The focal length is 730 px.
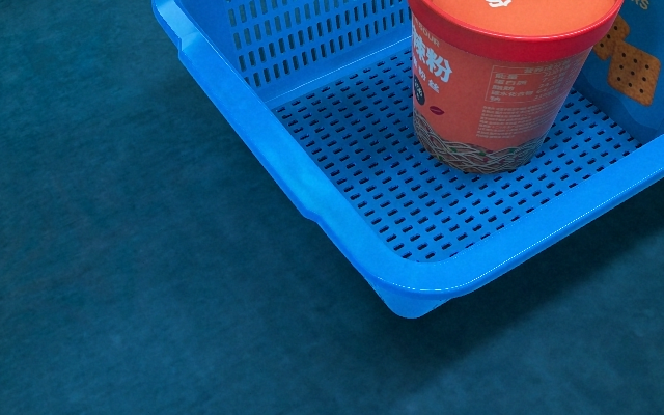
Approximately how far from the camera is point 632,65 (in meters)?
0.461

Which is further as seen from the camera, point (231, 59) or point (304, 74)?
point (304, 74)

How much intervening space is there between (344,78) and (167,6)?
0.152 metres

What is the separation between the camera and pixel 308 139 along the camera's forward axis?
48.7 cm

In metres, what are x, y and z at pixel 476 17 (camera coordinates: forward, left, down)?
(0.378, -0.075, -0.099)

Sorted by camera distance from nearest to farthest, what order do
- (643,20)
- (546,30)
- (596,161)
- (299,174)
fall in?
(299,174) < (546,30) < (643,20) < (596,161)

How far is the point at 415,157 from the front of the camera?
477 millimetres

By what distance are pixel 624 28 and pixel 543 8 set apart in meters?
0.101

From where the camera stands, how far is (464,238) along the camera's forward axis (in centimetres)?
43.9

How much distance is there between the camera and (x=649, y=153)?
0.347 metres

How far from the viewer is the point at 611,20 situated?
377 mm

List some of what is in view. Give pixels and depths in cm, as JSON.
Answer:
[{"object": "blue basket", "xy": [429, 286], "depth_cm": 30.2}]

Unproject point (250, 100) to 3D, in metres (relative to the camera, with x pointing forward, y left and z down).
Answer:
(0.367, 0.041, -0.054)

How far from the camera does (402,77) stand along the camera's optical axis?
52.3cm

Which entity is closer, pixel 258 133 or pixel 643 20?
pixel 258 133

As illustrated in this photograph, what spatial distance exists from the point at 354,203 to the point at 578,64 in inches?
6.02

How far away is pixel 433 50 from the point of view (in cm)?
40.4
